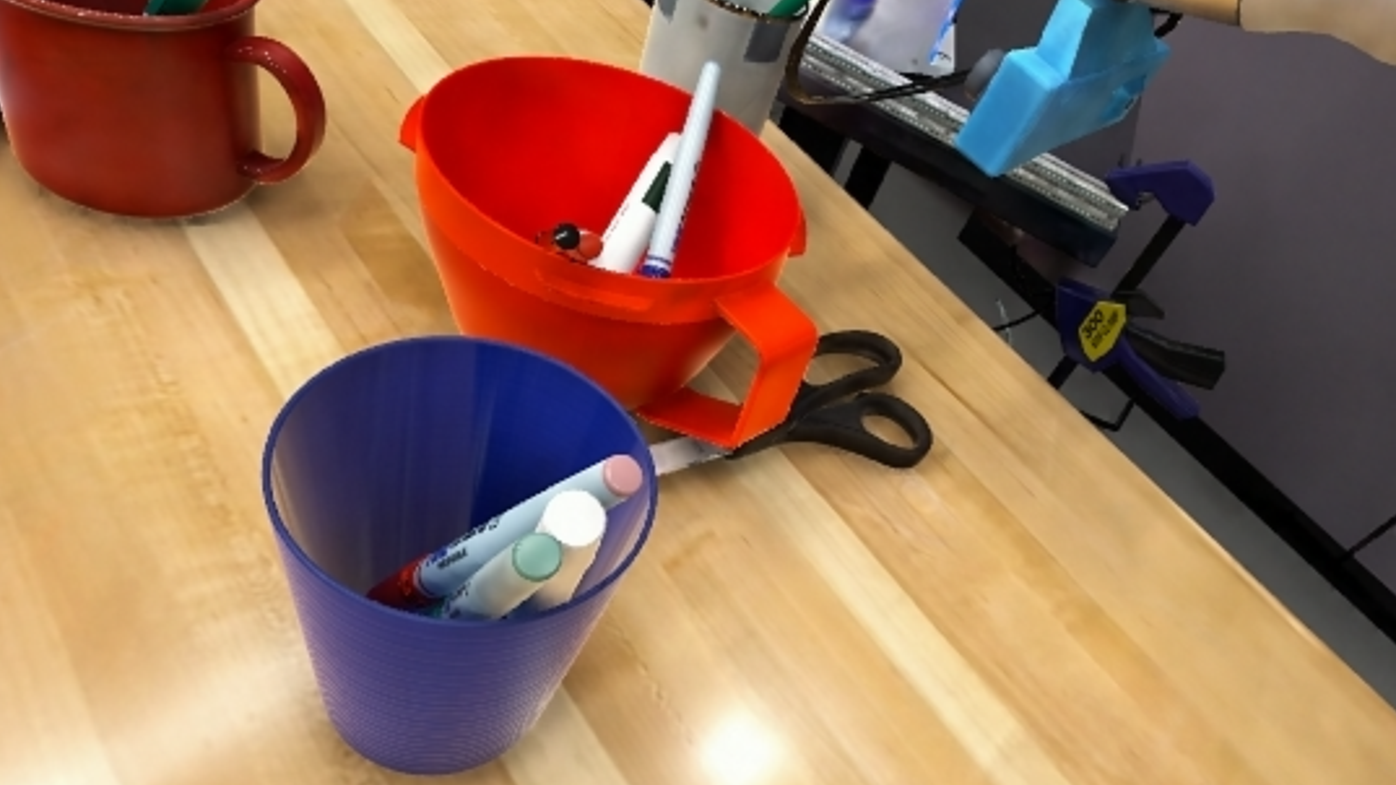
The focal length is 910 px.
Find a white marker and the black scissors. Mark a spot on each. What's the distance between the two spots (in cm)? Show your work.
White marker: at (692, 152), depth ≈ 36.0 cm
Black scissors: at (843, 422), depth ≈ 38.2 cm
Offset in the image plane ≈ 12.2 cm
Depth offset = 38.2 - 36.0 = 2.2 cm
Distance = √(offset in the image plane² + depth offset²) = √(12.2² + 2.2²) = 12.4 cm
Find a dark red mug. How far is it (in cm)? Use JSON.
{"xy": [185, 92], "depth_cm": 31.0}
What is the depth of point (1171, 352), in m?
0.77
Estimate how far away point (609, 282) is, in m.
0.28
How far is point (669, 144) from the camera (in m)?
0.37
